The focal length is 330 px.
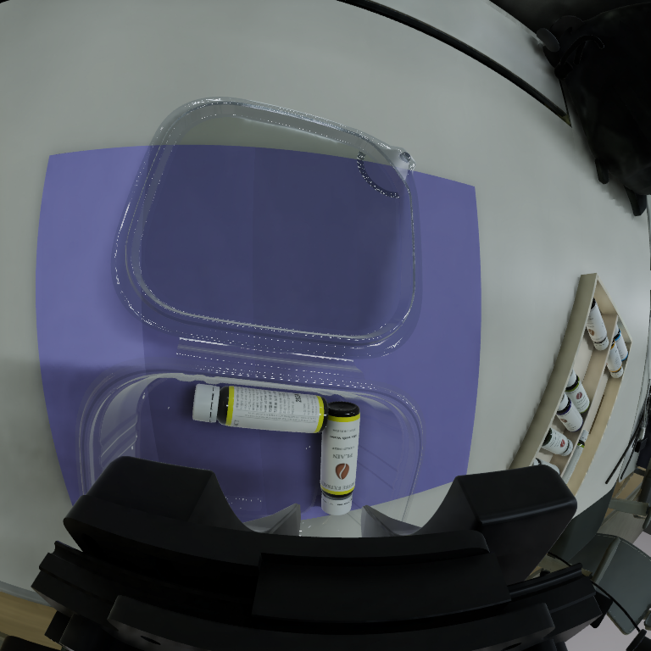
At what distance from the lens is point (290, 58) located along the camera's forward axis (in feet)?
0.62

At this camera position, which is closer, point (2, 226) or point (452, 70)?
point (2, 226)

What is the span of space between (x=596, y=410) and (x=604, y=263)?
0.21 metres

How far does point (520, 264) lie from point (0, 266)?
42.1 centimetres

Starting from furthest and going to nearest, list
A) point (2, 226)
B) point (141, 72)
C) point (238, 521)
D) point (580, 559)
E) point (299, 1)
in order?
point (580, 559), point (299, 1), point (141, 72), point (2, 226), point (238, 521)

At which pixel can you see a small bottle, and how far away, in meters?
(338, 468), 0.195 meters

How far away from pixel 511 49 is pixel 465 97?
0.17 metres

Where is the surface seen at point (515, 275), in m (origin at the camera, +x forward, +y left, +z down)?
(0.270, -0.177, -0.047)

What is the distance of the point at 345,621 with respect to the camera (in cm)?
2.4

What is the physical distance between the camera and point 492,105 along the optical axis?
25.4 centimetres

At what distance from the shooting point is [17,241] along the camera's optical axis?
0.470 feet

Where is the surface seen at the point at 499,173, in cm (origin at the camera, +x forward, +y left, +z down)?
(25.8, -16.4, -14.3)

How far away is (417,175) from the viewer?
0.23m

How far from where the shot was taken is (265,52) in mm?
184

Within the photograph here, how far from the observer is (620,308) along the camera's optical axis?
364 mm

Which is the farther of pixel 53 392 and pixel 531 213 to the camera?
pixel 531 213

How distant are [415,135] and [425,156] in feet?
0.06

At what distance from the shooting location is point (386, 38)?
8.38 inches
